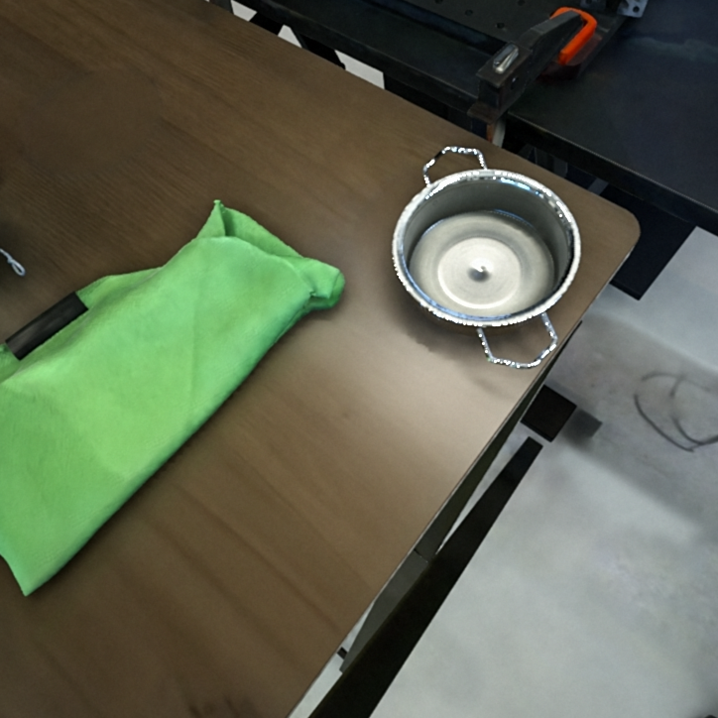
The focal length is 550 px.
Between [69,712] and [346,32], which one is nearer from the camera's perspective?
[69,712]

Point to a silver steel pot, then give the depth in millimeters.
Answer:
[461, 259], 327 millimeters

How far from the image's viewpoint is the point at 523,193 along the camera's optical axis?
31.3 centimetres

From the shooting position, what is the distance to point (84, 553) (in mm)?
289

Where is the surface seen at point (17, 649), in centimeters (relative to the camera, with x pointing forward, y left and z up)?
(27.5, 16.9, -14.3)

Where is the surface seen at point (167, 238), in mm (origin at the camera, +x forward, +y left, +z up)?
(360, 124, 78)

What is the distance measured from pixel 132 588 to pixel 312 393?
13.4 cm

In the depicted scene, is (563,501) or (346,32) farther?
(563,501)

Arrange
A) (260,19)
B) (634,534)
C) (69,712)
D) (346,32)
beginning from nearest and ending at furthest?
(69,712), (346,32), (260,19), (634,534)

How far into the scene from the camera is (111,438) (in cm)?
29.7

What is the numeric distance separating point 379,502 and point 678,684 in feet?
2.687

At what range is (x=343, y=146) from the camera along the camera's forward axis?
37.2 cm

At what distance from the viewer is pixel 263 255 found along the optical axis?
31.6 cm

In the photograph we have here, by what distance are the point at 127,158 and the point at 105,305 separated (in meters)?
0.132

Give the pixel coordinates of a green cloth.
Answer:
(150, 334)

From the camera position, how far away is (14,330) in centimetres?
34.7

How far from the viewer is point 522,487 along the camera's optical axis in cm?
95.4

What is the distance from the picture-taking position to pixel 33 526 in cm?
28.2

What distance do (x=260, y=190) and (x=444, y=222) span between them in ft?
0.407
